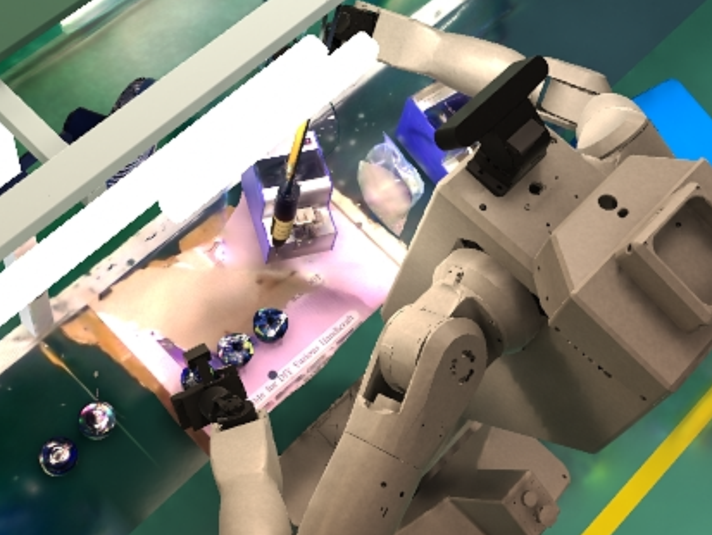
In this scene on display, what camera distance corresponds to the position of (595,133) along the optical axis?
163.2cm

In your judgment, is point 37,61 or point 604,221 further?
point 37,61

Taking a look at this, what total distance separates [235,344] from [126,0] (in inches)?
32.49

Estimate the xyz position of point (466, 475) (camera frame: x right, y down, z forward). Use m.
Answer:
(0.223, 0.421, 2.273)

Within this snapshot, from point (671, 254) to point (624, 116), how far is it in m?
0.34

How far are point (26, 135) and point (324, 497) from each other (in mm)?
568

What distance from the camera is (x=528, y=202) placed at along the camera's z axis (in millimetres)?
1423

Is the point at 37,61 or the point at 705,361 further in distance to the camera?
the point at 705,361

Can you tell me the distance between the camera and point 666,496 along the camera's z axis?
2.82 m

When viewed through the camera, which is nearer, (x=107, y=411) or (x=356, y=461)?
(x=356, y=461)

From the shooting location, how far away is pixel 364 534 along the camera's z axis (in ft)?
4.47

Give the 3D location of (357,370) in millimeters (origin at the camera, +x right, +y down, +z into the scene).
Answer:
(4, 261, 2835)

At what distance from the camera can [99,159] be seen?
1.23 meters

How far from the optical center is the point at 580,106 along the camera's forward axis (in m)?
1.97

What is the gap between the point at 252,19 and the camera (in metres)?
1.34

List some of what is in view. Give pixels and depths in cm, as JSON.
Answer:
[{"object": "clear plastic bag", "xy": [381, 185], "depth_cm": 213.5}]

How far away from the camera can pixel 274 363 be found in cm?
202.9

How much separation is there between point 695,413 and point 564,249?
5.831 feet
